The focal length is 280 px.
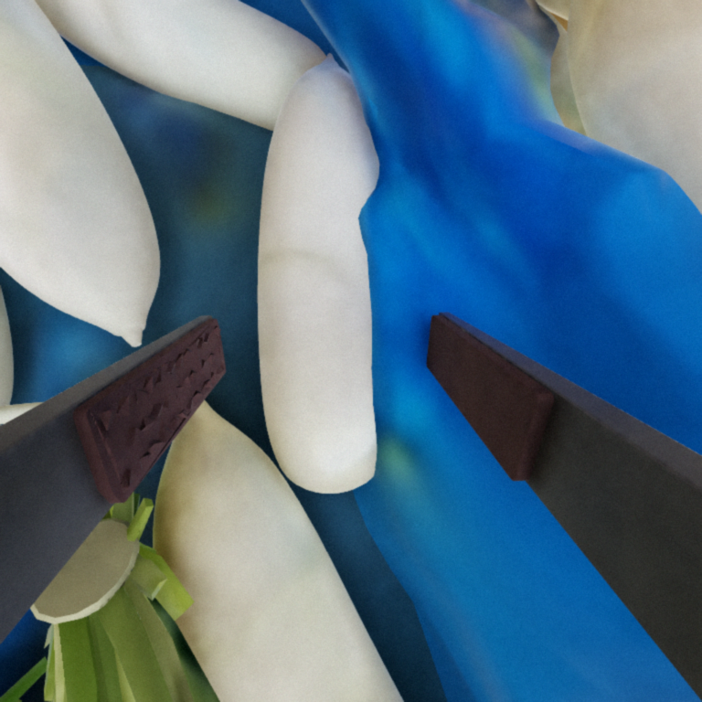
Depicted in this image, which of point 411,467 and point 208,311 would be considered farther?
point 208,311

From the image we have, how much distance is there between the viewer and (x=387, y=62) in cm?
9.4

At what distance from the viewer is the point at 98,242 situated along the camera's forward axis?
10.7 cm

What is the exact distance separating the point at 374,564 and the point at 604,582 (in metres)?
0.09

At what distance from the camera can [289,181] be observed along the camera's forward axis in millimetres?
112

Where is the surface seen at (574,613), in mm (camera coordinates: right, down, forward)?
(65, 76, 82)

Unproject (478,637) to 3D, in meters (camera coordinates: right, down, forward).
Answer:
(0.042, 0.095, 0.094)

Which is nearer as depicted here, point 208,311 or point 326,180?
point 326,180

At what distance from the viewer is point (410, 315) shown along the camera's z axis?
0.11 metres

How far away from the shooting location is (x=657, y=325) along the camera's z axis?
2.66 inches

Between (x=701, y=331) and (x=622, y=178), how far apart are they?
40mm

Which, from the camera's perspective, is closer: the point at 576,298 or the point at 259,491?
the point at 576,298

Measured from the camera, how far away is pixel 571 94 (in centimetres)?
11.4

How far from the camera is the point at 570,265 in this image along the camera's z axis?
3.13 inches

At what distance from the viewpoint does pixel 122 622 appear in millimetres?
68

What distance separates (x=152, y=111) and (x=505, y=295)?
21.6 centimetres

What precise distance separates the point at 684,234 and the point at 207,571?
0.16m
